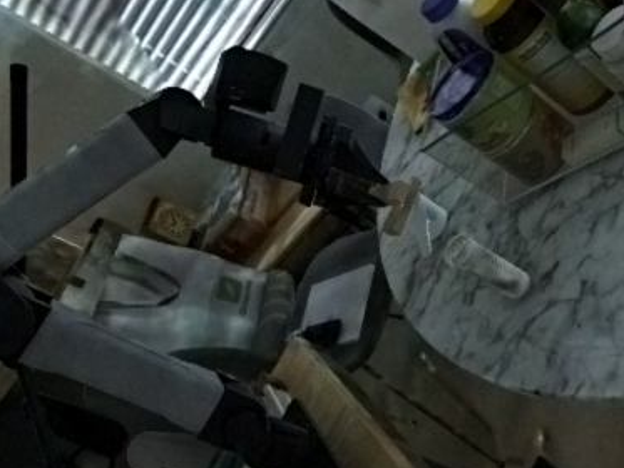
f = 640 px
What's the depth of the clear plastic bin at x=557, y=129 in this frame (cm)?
57.2
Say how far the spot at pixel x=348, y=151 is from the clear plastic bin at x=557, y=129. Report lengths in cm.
23.0
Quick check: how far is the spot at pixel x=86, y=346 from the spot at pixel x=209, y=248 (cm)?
172.8
